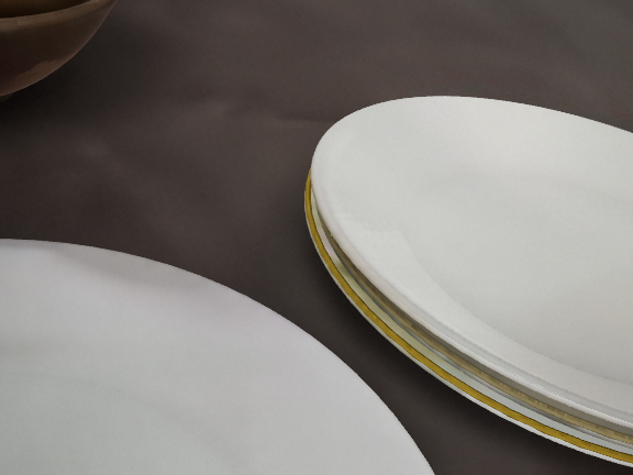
Depth ordering question: the spot at pixel [15, 430] in front of the spot at pixel [630, 278] relative to the camera? Yes or no?
Yes
Depth ordering question: the spot at pixel [87, 415] in front of the white plate seen at [567, 275] relative to the camera? Yes or no?
Yes
Depth ordering question: the spot at pixel [602, 360] in front of the spot at pixel [289, 426] relative to the camera? Yes or no?
No
Give an estimate of the distance between the spot at pixel [87, 415] and the white plate seen at [567, 275]. In m, please. Tell me briefly.
roughly 0.143 meters
What's the as-the-crow-flies distance from the spot at pixel [630, 278] to the spot at pixel [370, 219] in m? Tell me briefly.
~0.083 meters
Could you work out the distance between the spot at pixel [15, 430] and the spot at pixel [18, 33] in m? Answer in a sentence.
I'd say 0.122 meters.
